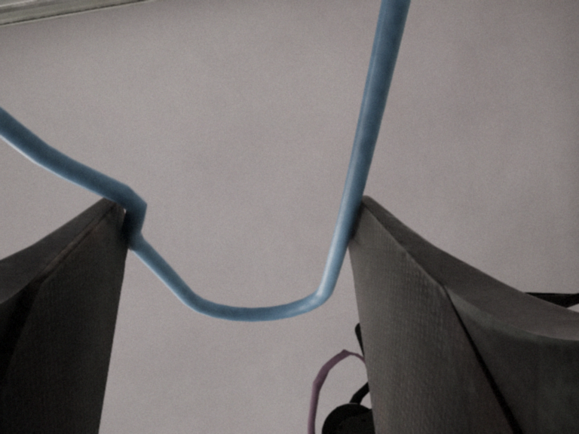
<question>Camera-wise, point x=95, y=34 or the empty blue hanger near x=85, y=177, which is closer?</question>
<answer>Going with the empty blue hanger near x=85, y=177.</answer>
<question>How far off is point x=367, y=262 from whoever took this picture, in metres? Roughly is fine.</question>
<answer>It's about 0.14 metres away.</answer>
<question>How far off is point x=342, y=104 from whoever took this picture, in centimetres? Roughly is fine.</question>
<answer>87 centimetres or so.</answer>
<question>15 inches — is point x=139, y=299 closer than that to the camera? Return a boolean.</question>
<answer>false</answer>
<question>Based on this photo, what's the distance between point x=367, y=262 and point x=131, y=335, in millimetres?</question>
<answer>Approximately 799 millimetres.</answer>
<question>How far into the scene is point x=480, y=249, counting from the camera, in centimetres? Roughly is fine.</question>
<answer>It's about 86 centimetres away.</answer>
